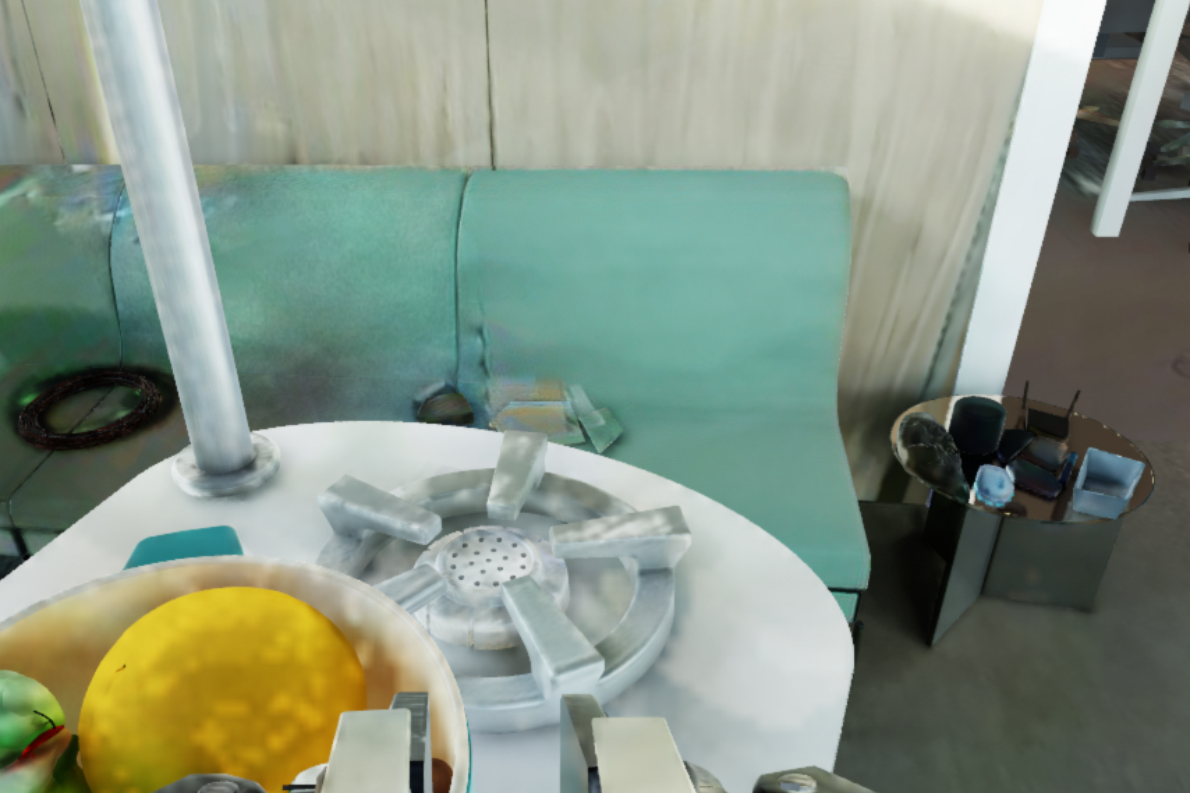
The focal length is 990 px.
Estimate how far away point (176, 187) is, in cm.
36.1
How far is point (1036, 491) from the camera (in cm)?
180.6
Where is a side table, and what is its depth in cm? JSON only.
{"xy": [966, 535], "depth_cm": 184.6}
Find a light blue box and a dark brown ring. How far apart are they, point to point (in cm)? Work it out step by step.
Light blue box: pixel (1095, 487), depth ≈ 180.7 cm
Dark brown ring: pixel (52, 439), depth ≈ 197.3 cm
Difference across the image ≈ 198.5 cm
Depth difference = 197.3 - 180.7 = 16.6 cm
Straight-line distance = sqrt(difference across the image^2 + depth difference^2) = sqrt(198.5^2 + 16.6^2) = 199.2 cm
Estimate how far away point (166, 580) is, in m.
0.244
